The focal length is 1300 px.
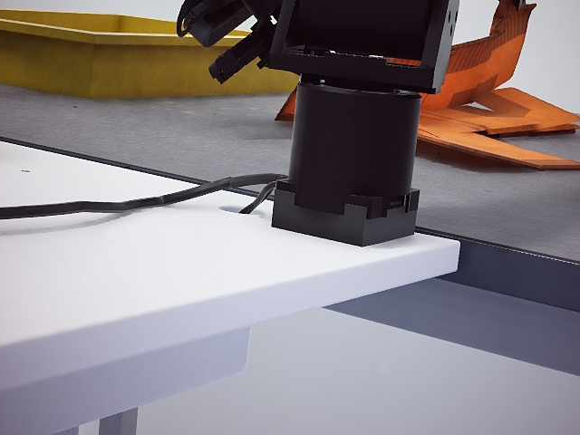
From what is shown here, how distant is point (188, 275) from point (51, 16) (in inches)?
37.67

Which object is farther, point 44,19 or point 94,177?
point 44,19

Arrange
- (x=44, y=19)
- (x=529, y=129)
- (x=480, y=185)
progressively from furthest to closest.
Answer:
1. (x=44, y=19)
2. (x=529, y=129)
3. (x=480, y=185)

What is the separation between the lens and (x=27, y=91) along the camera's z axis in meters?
1.141

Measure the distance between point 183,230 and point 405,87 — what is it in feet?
0.415

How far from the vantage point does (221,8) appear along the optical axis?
1.023 meters

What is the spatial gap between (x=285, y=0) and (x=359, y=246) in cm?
12.6

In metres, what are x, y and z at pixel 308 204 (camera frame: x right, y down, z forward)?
(0.009, -0.006, 0.622)

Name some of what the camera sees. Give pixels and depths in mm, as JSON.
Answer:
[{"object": "orange garment", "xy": [455, 128], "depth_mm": 1101}]

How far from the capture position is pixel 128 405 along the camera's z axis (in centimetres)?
51.9

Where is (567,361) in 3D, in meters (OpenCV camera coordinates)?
(0.144, 0.074, 0.672)

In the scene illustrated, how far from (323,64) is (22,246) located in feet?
0.575

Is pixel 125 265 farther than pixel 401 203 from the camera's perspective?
No

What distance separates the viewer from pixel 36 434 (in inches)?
18.71

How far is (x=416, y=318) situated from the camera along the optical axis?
0.721 metres

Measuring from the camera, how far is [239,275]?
520 mm

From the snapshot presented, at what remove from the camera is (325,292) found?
0.550 metres

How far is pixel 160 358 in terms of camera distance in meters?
0.531
